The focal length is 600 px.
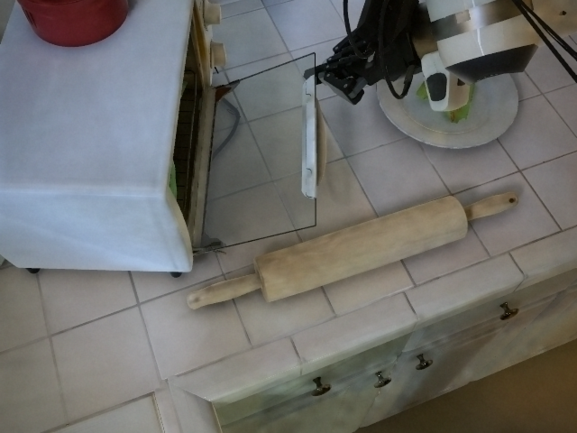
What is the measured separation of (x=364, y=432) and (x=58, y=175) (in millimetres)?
1203

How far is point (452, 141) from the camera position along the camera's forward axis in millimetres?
863

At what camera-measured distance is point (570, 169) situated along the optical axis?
867 mm

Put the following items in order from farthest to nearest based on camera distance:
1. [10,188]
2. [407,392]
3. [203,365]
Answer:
[407,392] → [203,365] → [10,188]

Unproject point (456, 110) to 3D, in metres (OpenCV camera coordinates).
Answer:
(0.250, -0.158, 0.900)

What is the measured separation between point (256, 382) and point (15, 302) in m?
0.320

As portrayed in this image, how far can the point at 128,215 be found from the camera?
62.5 cm

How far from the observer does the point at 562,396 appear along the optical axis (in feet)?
5.288

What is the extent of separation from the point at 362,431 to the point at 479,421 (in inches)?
12.07

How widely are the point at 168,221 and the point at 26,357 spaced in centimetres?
26.4

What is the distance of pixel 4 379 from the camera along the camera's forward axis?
0.709 meters

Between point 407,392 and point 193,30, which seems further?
point 407,392

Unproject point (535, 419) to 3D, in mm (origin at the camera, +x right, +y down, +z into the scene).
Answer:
(646, 530, 1582)

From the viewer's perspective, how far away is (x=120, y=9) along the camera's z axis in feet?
2.310

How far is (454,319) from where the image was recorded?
2.860 feet

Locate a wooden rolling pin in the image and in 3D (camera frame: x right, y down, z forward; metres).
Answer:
(278, 265), at (-0.012, 0.059, 0.724)

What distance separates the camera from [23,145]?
0.628 meters

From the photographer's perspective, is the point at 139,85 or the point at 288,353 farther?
the point at 288,353
